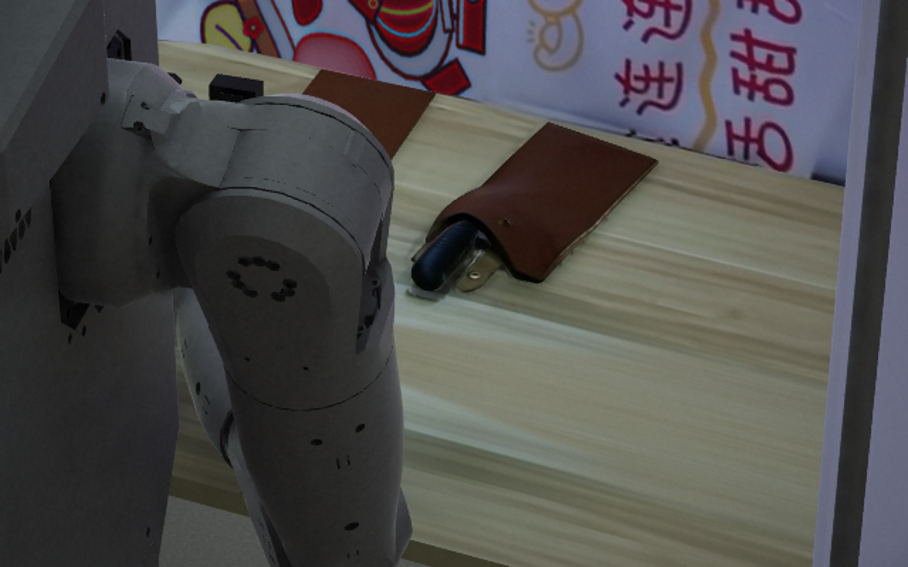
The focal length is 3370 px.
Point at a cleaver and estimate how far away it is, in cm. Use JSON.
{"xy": [429, 275], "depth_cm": 289.2}
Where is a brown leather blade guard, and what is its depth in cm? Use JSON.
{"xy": [528, 209], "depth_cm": 297.5}
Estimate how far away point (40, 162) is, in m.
1.884
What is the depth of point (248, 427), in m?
2.220
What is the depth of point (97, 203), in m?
2.043
